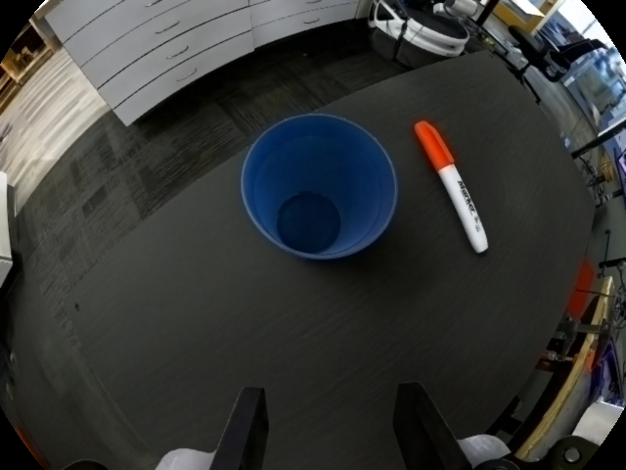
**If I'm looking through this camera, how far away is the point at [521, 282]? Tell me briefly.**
About 7.9 inches.

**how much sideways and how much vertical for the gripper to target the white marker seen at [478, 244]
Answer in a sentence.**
Move 5.7 inches to the right and 1.6 inches up to align with the white marker seen at [478, 244].

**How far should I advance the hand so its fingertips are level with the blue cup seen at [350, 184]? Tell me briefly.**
Something like 3.9 inches.

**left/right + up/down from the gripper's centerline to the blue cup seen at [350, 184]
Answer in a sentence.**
It needs 0.7 inches to the right and 3.3 inches up.

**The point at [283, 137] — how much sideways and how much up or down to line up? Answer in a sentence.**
Shift it 0.9 inches to the left and 4.1 inches up.

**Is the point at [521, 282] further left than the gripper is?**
no

